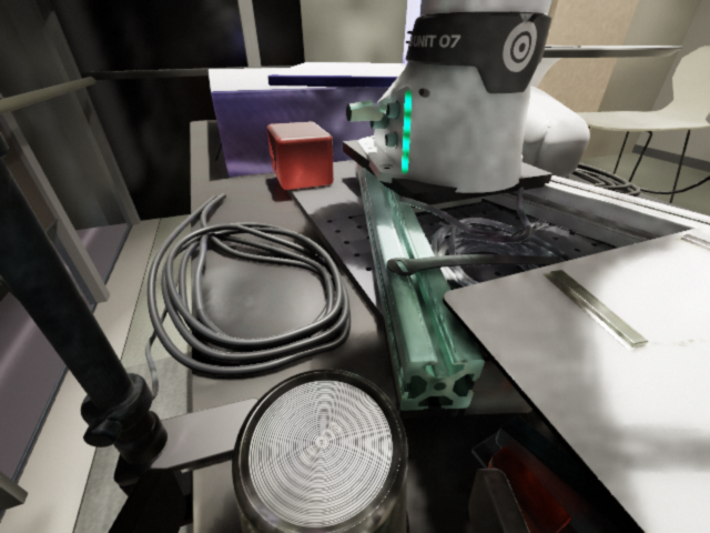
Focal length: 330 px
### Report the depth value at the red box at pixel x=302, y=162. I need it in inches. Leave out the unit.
16.8

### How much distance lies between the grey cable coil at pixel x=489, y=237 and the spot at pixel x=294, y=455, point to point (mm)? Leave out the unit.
224

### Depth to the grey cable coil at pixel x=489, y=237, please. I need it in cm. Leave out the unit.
26.7

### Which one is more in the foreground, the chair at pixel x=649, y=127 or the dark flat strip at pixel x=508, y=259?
dark flat strip

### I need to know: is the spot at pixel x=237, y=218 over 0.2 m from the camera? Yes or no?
yes

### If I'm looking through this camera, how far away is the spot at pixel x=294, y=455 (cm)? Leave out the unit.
10.4

